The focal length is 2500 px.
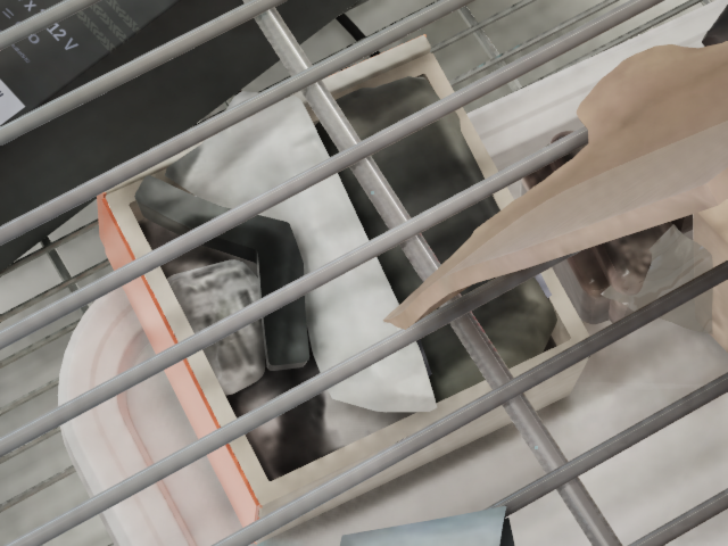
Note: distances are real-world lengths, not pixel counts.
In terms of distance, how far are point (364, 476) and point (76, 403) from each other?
5.8cm

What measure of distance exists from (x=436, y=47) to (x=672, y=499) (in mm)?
338

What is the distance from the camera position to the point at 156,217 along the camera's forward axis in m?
0.88

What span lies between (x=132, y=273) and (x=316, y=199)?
1.262ft

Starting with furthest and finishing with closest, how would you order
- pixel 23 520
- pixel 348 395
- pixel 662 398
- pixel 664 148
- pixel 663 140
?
pixel 23 520
pixel 662 398
pixel 348 395
pixel 663 140
pixel 664 148

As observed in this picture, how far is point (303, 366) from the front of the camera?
2.920ft

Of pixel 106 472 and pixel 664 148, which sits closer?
pixel 664 148

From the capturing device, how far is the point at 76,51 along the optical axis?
3.449ft

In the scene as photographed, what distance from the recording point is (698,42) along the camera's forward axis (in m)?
0.99

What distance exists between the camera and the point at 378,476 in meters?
0.90

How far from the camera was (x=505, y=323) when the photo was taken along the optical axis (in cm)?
87.4

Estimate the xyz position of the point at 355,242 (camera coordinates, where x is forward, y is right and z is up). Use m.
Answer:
(0.878, -0.003, 0.011)

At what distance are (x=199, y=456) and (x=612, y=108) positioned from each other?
109 millimetres

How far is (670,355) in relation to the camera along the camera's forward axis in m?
0.94

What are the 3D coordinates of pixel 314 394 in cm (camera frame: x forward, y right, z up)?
(48.9, -1.0, -2.4)

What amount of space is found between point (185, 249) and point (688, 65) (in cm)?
10.9

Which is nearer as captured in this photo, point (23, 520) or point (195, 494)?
point (195, 494)

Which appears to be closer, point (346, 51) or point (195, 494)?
point (346, 51)

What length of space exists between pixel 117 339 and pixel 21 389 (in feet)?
1.09

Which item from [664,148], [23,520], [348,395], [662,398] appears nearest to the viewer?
[664,148]

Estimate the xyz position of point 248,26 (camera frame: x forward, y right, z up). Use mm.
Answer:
(1129, -52, 111)

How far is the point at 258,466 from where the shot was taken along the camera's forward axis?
2.809ft

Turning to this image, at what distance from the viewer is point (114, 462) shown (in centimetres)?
90.9
